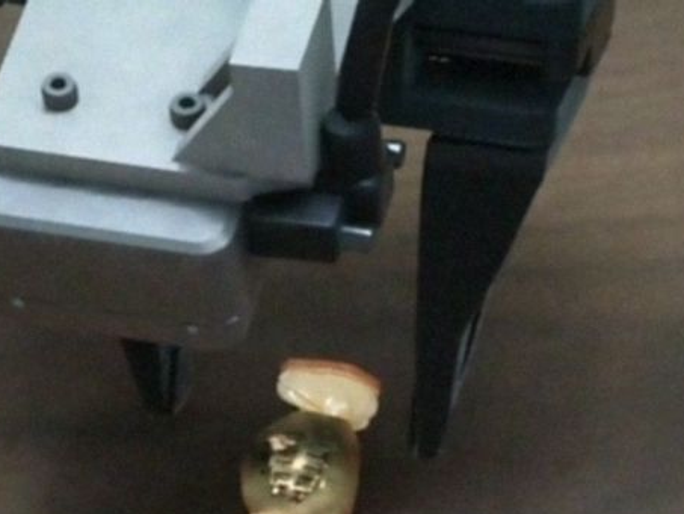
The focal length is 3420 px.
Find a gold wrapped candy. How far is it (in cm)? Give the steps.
Pixel: (298, 511)
Opposite edges: (246, 453), (356, 491)
Size in pixels = sqrt((356 - 246)^2 + (491 - 453)^2) = 116 px
Real size: about 2.1 cm
Distance from the camera = focal length * real size / size in pixels = 3420 * 2.1 / 116 = 61.9 cm
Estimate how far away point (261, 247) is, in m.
0.511
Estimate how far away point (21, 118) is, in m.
0.514
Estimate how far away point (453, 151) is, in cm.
55.8
